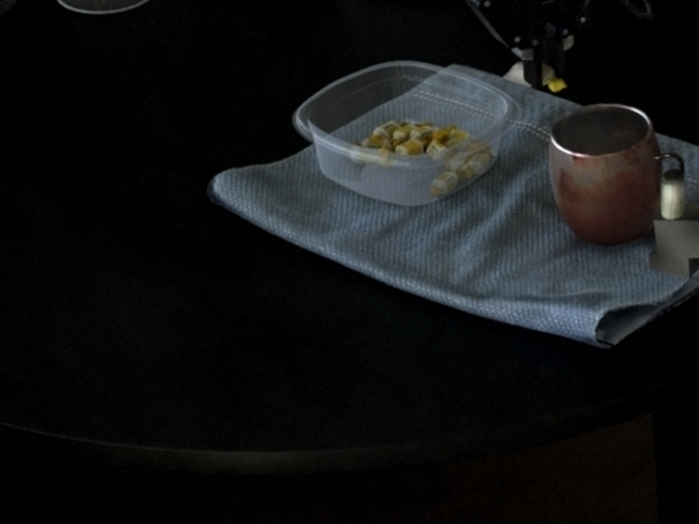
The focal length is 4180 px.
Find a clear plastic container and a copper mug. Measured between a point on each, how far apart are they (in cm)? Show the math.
Clear plastic container: at (341, 106), depth ≈ 366.6 cm
Copper mug: at (606, 140), depth ≈ 354.5 cm
Difference across the image ≈ 23.1 cm
Depth difference = 366.6 - 354.5 = 12.1 cm
Total distance = √(difference across the image² + depth difference²) = √(23.1² + 12.1²) = 26.1 cm
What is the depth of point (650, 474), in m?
4.616
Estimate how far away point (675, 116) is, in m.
3.731
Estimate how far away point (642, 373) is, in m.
3.345
